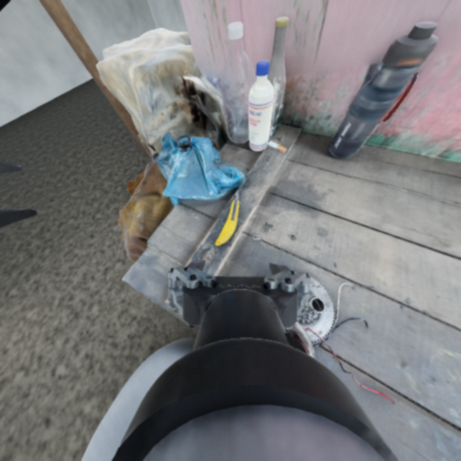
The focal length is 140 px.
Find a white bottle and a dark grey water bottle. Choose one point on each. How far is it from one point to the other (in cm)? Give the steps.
White bottle: at (258, 109), depth ≈ 36.2 cm
Dark grey water bottle: at (353, 127), depth ≈ 34.9 cm
Gap in the image plane ≈ 23.8 cm
Depth gap = 36.2 − 34.9 = 1.3 cm
Straight-line distance = √(gap in the image plane² + depth gap²) = √(23.8² + 1.3²) = 23.8 cm
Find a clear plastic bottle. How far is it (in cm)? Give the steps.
Position in the image: (230, 82)
Opposite edges: (220, 88), (249, 91)
Size in pixels = √((249 − 220)² + (91 − 88)²) = 29 px
Physical size ≈ 7.6 cm
Distance = focal length × physical size / size in pixels = 140 × 7.6 / 29 = 36.7 cm
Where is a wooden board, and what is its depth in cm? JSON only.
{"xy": [266, 166], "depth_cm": 42.1}
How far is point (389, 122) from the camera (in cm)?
37.8
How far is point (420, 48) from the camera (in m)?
0.234
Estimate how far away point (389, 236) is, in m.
0.322
